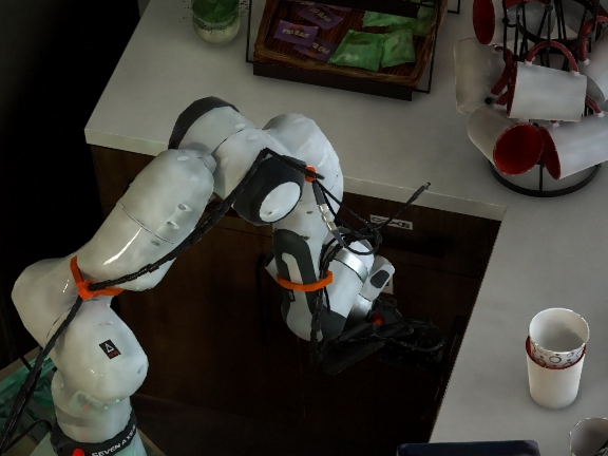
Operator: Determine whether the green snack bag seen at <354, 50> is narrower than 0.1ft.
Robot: no
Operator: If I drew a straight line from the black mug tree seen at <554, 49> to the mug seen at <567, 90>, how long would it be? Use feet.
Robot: 0.7
